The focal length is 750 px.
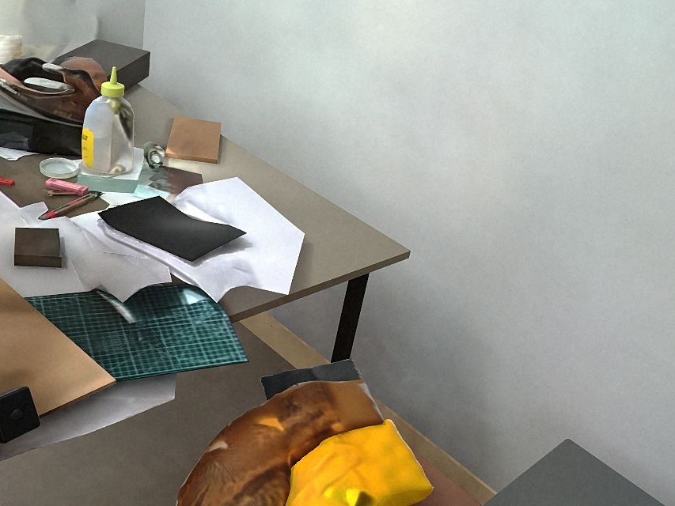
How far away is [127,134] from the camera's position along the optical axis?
1.530 meters

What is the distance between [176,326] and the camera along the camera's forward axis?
3.718 feet

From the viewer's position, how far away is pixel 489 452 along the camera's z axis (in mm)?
1809

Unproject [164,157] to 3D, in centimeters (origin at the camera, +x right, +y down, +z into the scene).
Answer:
(-38.7, -21.3, 167.6)

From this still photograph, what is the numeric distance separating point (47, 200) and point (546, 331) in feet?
3.455

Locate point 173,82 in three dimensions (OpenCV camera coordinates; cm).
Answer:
(-52.1, -54.3, 238.7)

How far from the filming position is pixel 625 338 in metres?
1.482

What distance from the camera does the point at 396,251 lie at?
4.866 feet

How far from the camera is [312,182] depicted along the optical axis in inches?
80.09

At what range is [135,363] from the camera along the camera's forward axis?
3.431ft

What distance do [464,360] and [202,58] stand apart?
1.197 metres

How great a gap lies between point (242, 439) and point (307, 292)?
0.969 ft

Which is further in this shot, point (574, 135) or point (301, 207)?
point (301, 207)

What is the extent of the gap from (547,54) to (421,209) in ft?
1.582

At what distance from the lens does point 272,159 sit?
6.989 ft

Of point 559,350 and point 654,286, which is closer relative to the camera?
point 654,286

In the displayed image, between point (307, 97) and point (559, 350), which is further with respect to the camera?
point (307, 97)
